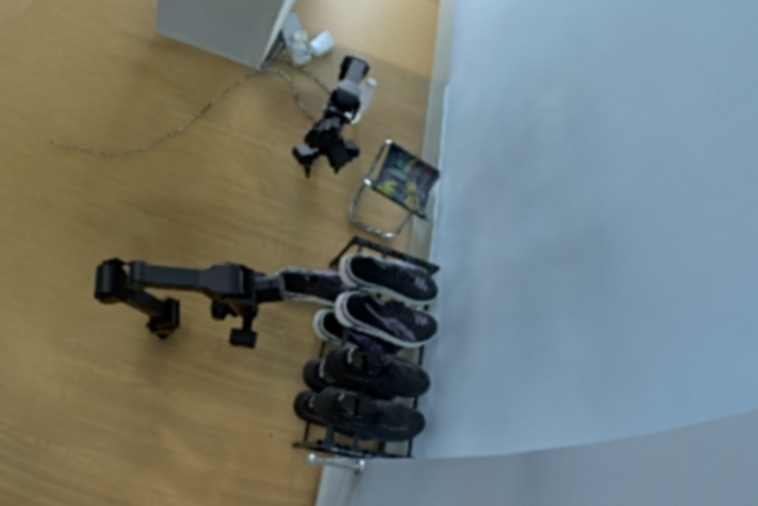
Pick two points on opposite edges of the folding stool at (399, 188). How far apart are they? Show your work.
True span: about 29.3 cm
Endpoints: (379, 235), (415, 155)
Apparent span = sqrt((415 - 379)^2 + (235 - 155)^2) = 88 px
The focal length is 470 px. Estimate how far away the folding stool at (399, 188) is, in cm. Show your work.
Distance from the camera = focal length * true span / apparent span = 470 * 29.3 / 88 = 156.5 cm
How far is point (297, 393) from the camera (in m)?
1.255
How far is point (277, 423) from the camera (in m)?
1.198
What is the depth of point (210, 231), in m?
1.338
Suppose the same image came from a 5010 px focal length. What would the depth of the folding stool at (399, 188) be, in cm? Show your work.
Distance from the camera = focal length * true span / apparent span = 5010 * 29.3 / 88 = 1668.1 cm
